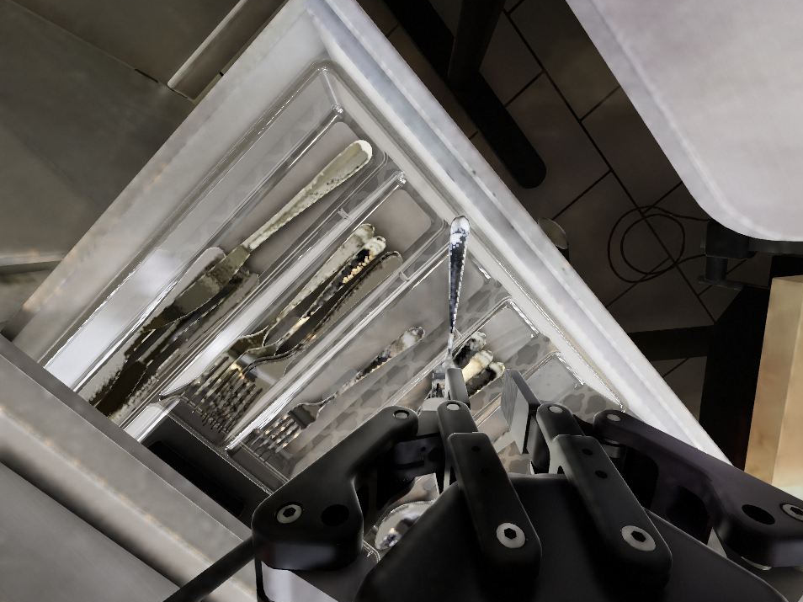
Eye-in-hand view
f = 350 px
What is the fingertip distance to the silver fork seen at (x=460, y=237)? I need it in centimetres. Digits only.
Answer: 10.8
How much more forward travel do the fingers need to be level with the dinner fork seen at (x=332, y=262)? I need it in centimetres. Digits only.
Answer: 12.1
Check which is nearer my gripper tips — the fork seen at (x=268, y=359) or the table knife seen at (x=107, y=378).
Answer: fork
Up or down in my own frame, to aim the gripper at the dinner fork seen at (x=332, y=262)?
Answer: up
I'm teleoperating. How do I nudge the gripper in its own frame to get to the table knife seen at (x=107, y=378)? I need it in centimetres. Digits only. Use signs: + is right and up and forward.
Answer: -28.7, -4.6, 11.5
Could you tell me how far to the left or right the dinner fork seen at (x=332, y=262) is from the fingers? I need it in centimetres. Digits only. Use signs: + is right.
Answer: -9.8
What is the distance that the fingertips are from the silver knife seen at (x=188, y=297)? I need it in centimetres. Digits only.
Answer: 24.1
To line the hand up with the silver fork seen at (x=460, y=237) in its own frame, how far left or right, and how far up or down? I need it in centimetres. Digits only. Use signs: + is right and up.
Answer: -0.2, 6.8
